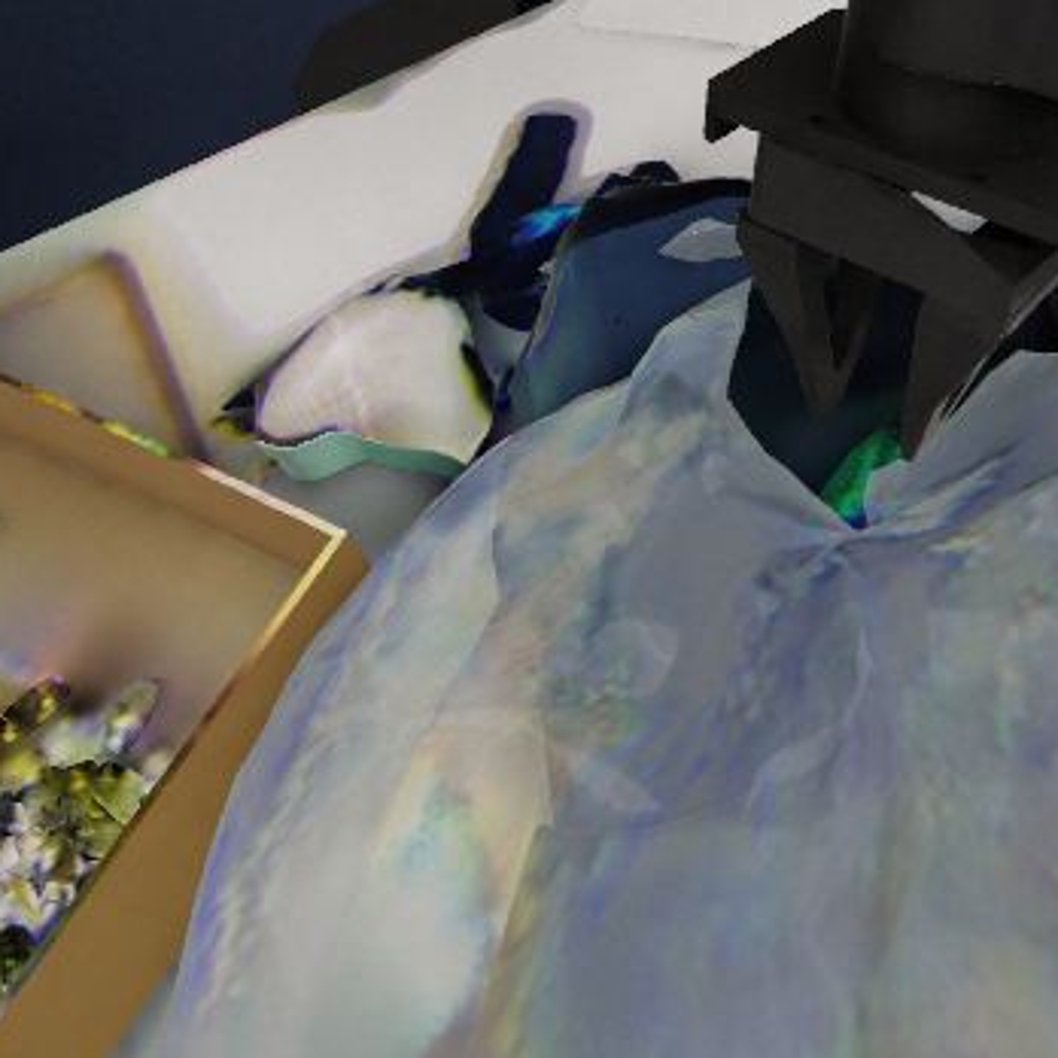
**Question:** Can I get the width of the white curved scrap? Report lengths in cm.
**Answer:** About 8.2 centimeters across.

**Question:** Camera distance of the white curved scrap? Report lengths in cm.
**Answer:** Approximately 39.4 centimeters.

